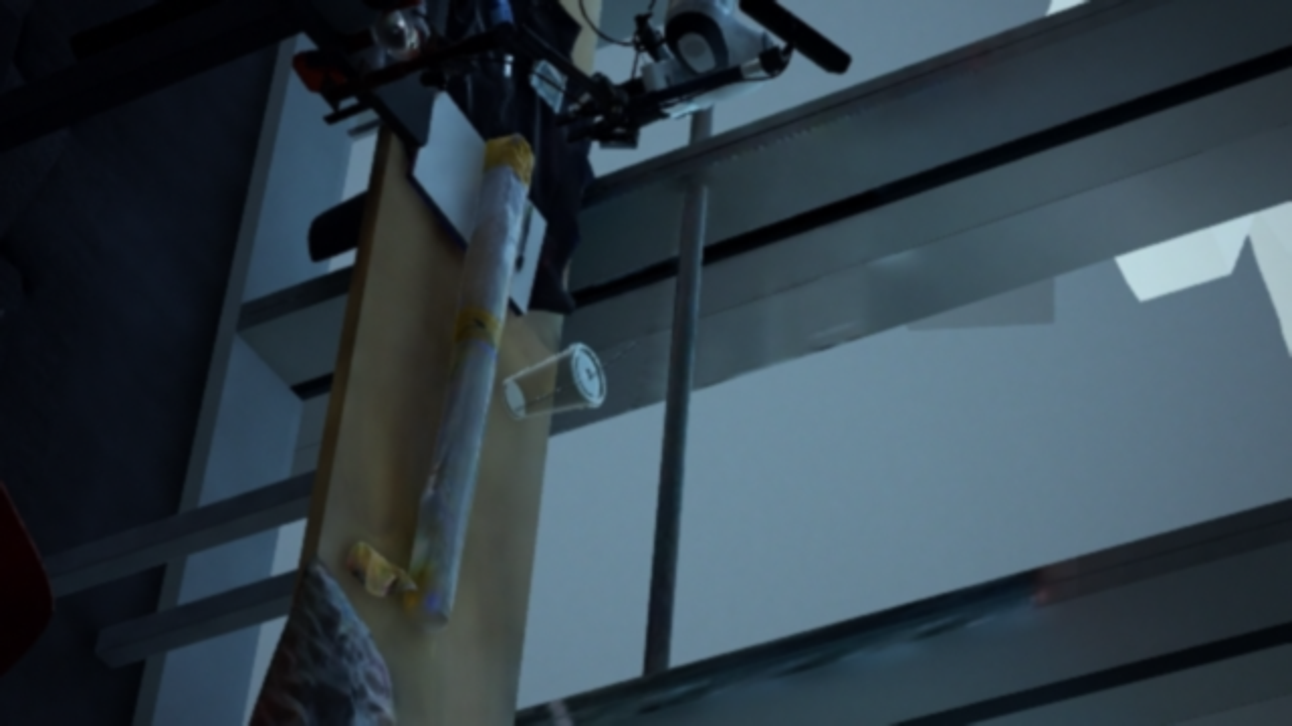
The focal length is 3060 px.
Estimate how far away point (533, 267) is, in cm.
449.5
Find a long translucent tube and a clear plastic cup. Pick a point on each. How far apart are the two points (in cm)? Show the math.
Long translucent tube: pixel (433, 577), depth ≈ 393.8 cm
Clear plastic cup: pixel (521, 402), depth ≈ 432.3 cm
Gap in the image plane ≈ 24.2 cm
Depth gap = 432.3 - 393.8 = 38.5 cm
Total distance = √(gap in the image plane² + depth gap²) = √(24.2² + 38.5²) = 45.5 cm
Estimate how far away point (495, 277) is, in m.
4.266
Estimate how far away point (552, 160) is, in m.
4.643
